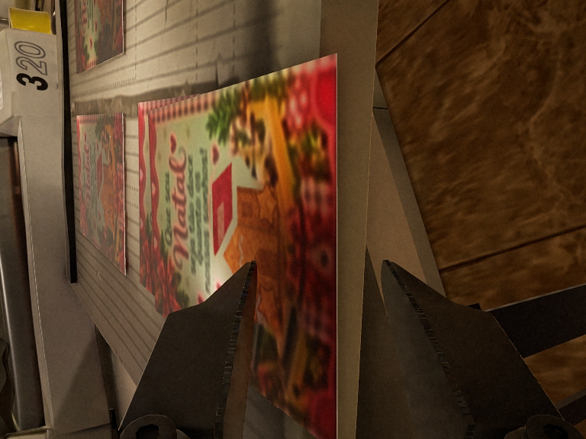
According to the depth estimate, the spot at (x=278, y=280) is 14.2cm from the camera.
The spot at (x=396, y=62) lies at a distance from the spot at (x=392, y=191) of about 112.1cm.
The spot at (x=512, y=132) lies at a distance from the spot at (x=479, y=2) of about 29.1cm.
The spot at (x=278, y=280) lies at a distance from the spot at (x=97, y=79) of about 26.9cm.
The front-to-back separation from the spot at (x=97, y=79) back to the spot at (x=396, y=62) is 88.2cm.
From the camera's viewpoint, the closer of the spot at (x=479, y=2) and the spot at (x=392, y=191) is the spot at (x=392, y=191).
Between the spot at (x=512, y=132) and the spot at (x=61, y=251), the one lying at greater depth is the spot at (x=512, y=132).
